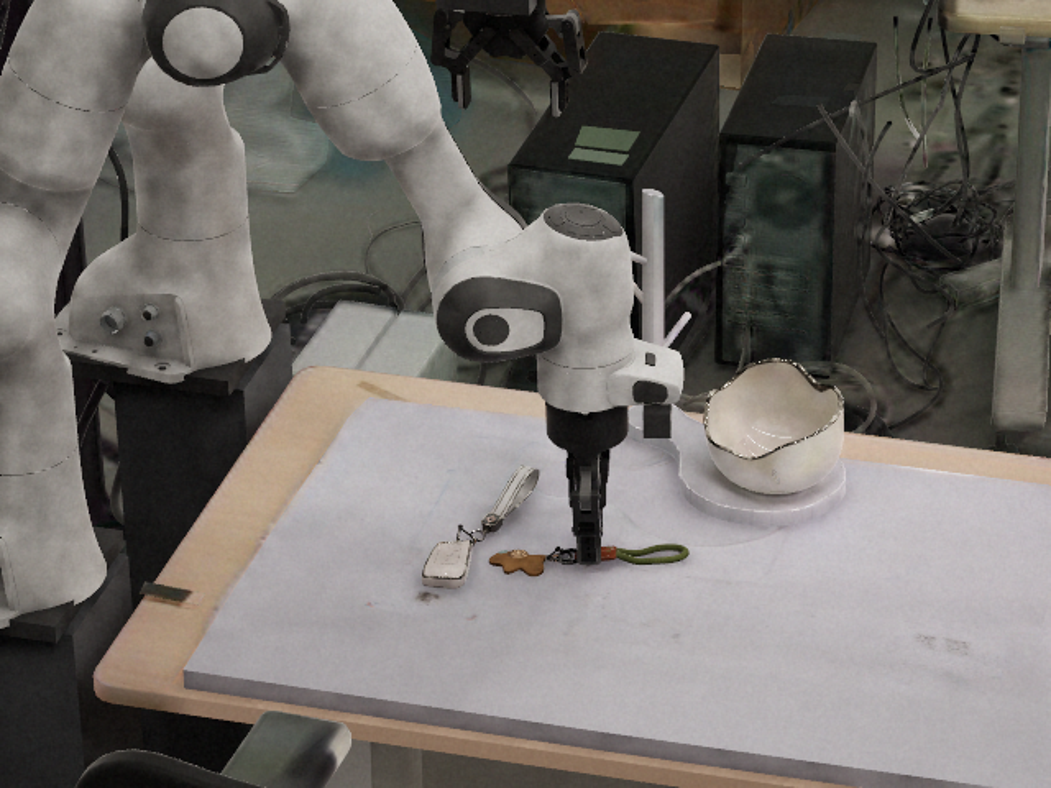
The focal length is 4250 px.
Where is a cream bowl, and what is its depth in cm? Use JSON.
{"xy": [797, 419], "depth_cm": 405.9}
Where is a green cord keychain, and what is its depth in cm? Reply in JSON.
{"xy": [534, 563], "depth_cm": 392.6}
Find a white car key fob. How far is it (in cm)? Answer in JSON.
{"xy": [442, 565], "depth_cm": 390.4}
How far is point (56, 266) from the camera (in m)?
3.729
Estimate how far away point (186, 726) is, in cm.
446.2
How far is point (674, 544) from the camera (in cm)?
394.5
